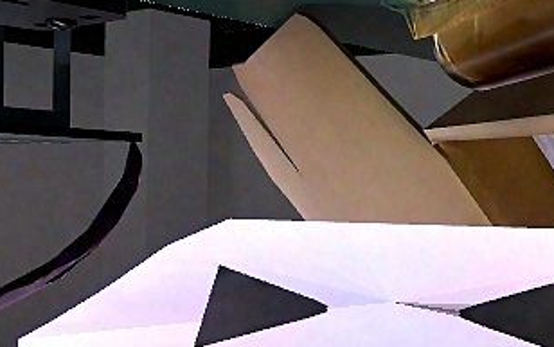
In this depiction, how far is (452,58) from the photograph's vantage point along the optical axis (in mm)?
387

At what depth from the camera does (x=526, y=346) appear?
0.219ft

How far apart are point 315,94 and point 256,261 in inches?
18.15

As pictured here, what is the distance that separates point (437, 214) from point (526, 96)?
0.18 meters

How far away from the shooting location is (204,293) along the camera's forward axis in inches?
3.07

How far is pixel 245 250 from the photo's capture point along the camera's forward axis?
7.9 centimetres

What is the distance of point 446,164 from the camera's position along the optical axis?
1.418 feet

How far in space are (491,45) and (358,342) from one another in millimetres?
290

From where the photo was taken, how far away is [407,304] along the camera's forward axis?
2.82 inches

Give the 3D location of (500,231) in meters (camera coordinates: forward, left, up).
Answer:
(0.078, -0.020, -0.005)

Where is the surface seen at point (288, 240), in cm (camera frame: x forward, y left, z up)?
(7.9, -0.1, -0.6)

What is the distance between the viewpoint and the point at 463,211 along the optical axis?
17.89 inches

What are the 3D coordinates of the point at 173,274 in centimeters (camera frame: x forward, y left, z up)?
(8.0, 0.9, -0.9)

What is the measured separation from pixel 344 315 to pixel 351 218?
59.1cm

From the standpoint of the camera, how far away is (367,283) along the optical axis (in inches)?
2.90

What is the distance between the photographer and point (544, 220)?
0.44m

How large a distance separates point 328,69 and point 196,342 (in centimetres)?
42.4
